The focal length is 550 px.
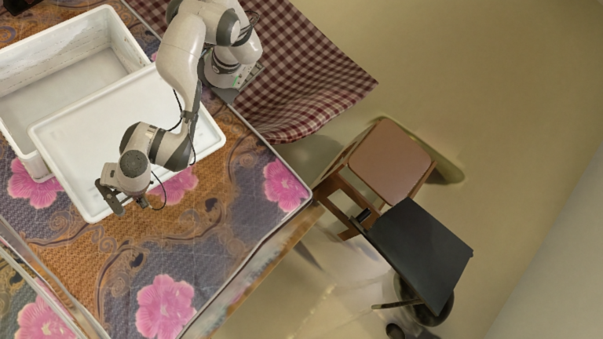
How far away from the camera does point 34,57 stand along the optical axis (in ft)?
6.142

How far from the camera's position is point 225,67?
204.8cm

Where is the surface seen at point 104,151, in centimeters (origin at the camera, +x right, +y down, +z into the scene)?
(-62.1, -5.6, 172.1)

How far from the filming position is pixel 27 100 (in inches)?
78.11

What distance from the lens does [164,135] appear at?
1.451 m

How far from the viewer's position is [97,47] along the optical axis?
6.814 feet

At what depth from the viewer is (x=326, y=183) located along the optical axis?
242.4cm

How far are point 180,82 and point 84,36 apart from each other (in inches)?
28.17

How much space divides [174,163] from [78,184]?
1.368 ft

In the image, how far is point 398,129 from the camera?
7.764 feet

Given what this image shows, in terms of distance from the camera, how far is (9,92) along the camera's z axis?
6.446 feet

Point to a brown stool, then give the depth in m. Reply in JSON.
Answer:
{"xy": [397, 162], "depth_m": 2.319}

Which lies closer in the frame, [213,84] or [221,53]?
[221,53]

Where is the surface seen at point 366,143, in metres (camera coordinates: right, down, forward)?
(0.272, -0.107, 2.300)

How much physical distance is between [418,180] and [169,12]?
4.163 ft

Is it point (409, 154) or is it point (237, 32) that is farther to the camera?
point (409, 154)

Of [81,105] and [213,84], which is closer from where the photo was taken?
[81,105]

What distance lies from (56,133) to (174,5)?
55.5 cm
